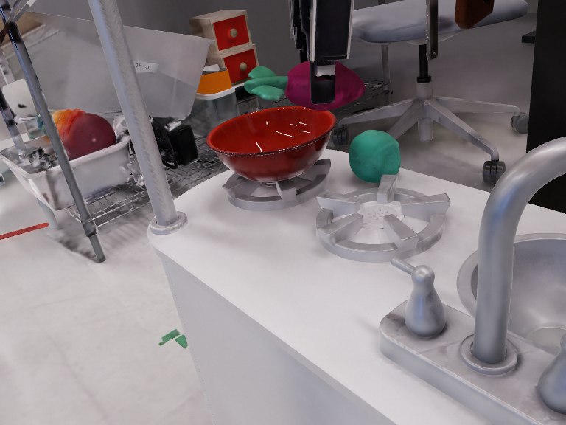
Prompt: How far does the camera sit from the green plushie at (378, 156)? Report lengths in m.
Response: 0.589

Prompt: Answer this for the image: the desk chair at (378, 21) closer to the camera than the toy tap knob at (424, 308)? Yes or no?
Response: no

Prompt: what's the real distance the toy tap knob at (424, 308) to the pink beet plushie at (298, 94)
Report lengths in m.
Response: 0.227

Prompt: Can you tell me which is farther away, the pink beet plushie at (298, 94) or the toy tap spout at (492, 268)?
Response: pink beet plushie

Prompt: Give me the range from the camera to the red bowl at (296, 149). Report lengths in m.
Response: 0.555

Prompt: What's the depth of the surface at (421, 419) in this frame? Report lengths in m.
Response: 0.323

